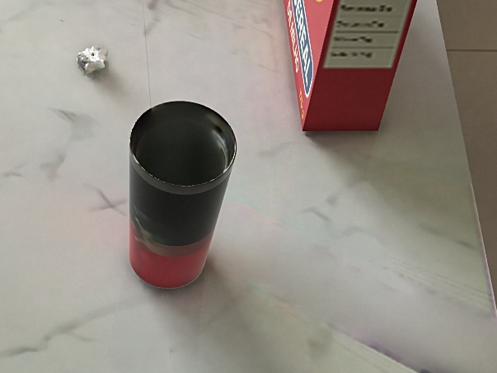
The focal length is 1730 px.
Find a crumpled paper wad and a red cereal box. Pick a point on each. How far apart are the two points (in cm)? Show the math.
Crumpled paper wad: at (87, 65), depth ~ 159.2 cm
Red cereal box: at (341, 35), depth ~ 148.1 cm
Difference across the image ~ 23.0 cm
Depth difference = 159.2 - 148.1 = 11.1 cm
Distance = sqrt(difference across the image**2 + depth difference**2) = sqrt(23.0**2 + 11.1**2) = 25.5 cm
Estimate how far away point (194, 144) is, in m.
1.42
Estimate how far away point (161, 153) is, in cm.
142.3
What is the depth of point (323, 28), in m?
1.49
